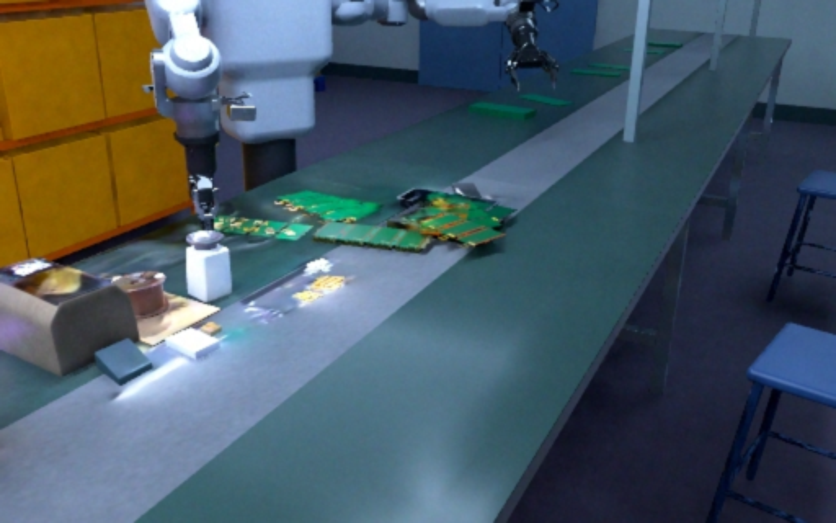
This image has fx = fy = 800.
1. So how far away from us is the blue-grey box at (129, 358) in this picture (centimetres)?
100.0
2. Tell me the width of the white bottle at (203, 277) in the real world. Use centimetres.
6.4
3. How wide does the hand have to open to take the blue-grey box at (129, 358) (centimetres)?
5.3
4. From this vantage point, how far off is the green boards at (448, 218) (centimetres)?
148.5
